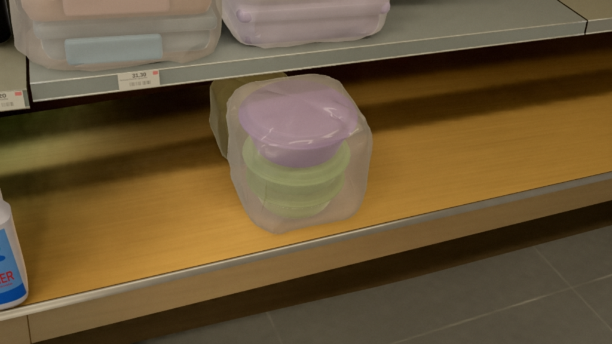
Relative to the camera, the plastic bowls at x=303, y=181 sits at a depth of 97.1 centimetres.
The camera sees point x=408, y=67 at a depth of 152.0 centimetres.
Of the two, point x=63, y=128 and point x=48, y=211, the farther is point x=63, y=128.
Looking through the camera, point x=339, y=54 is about 98.3 centimetres away.
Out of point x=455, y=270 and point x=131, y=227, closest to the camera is point x=131, y=227.
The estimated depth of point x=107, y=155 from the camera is 118.8 centimetres.
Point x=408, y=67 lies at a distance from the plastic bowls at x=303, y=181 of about 65.6 centimetres.
